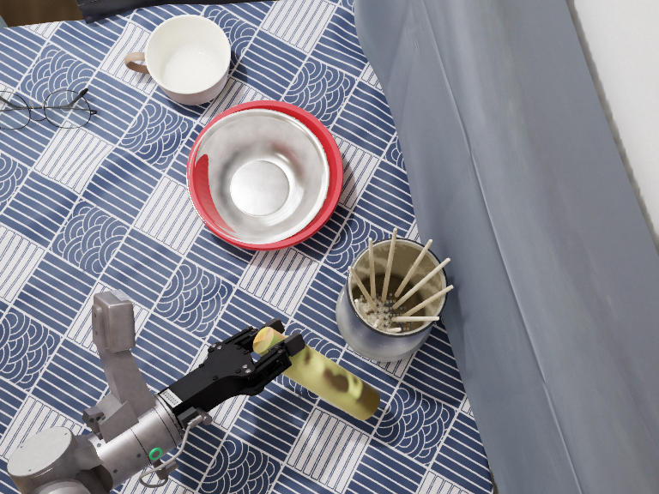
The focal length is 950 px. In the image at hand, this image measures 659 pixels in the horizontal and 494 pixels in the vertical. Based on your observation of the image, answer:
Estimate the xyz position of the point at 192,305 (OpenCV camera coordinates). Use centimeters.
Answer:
(-16.5, 7.1, 114.3)

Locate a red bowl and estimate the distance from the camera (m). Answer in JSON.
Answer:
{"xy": [197, 184], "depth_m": 1.132}

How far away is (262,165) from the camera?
118.4 cm

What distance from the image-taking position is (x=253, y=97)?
47.49 inches

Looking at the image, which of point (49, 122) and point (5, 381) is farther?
point (49, 122)

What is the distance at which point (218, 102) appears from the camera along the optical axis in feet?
3.94

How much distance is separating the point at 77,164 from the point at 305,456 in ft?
1.49

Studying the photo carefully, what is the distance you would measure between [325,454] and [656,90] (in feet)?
2.31

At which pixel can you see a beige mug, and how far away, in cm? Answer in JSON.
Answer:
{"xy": [176, 48], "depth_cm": 121.0}

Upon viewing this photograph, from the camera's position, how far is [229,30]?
123.1 cm

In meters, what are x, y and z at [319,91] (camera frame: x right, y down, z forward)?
(-0.013, -0.199, 1.208)

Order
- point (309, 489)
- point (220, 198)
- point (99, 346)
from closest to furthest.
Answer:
point (99, 346) < point (309, 489) < point (220, 198)

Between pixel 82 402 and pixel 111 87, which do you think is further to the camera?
pixel 111 87

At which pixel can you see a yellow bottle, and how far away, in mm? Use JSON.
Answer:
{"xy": [305, 369], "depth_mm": 982}

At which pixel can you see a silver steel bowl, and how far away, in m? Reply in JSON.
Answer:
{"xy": [277, 177], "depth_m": 1.181}

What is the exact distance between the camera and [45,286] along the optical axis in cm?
114.2

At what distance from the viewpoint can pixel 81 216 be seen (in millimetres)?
1166

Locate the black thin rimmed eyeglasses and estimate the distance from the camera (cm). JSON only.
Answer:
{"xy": [78, 112], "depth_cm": 117.7}

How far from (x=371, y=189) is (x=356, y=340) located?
20.0cm

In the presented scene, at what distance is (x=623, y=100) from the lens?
1.809 ft

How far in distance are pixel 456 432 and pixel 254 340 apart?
289 millimetres

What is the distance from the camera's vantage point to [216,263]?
3.795 ft
